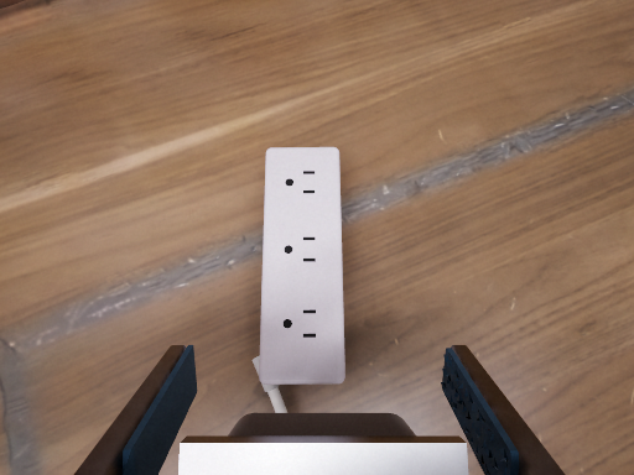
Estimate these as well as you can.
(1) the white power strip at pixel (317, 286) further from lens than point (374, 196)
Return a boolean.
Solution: False
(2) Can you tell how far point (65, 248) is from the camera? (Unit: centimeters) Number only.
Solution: 28.0
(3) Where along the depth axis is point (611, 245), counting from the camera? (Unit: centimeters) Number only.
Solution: 28.0
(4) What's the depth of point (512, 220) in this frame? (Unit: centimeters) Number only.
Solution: 28.5
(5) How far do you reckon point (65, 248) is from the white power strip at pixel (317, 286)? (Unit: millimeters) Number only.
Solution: 187
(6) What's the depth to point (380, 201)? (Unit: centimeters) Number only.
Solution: 29.0
